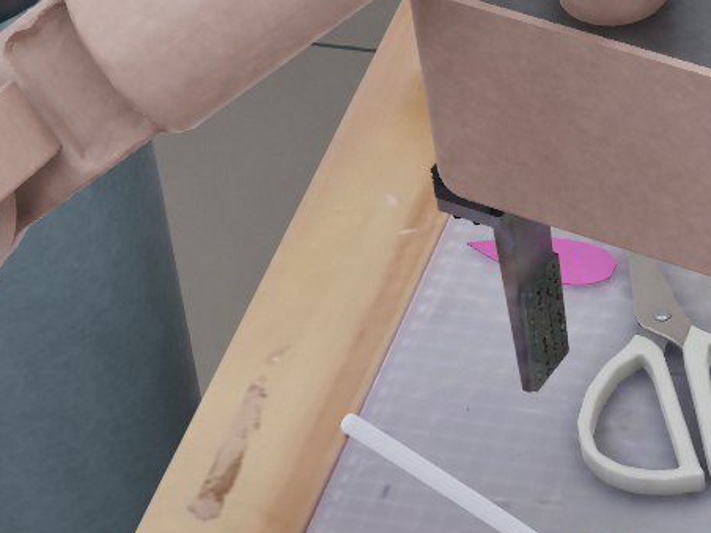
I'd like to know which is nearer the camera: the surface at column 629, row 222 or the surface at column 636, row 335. surface at column 629, row 222
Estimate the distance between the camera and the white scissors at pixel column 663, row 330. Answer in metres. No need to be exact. 1.8
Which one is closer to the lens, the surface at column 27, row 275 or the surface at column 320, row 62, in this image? surface at column 27, row 275
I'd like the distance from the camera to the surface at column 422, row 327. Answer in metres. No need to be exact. 1.8
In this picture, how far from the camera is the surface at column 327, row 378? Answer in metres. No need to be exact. 1.8
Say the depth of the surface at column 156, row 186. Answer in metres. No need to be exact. 2.0
